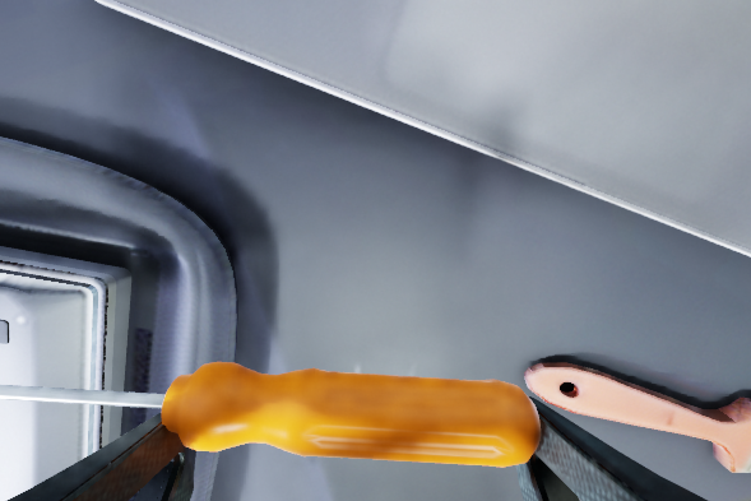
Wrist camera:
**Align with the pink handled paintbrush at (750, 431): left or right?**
Right.

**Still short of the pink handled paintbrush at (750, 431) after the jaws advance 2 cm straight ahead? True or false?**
True.

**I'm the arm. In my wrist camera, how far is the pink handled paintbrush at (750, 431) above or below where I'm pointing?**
Down: 6.8 cm.

